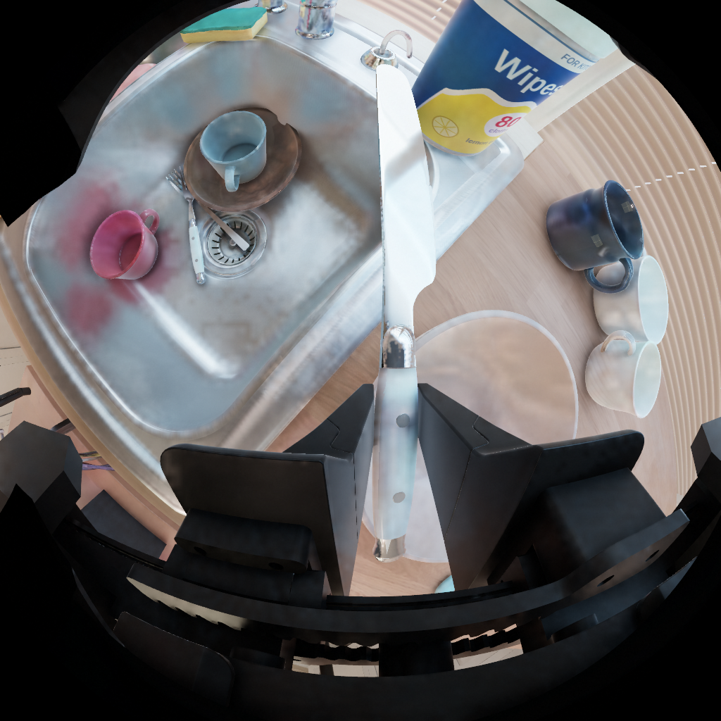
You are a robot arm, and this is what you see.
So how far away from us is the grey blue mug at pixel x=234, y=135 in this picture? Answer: Around 32.1 cm
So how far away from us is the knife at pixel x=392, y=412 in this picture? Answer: Around 9.6 cm
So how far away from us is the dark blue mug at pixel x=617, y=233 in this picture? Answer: Around 23.1 cm
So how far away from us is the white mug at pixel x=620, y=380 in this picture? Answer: Around 23.6 cm
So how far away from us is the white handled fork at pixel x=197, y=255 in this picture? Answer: Around 36.5 cm
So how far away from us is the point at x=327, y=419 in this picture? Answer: Around 7.7 cm
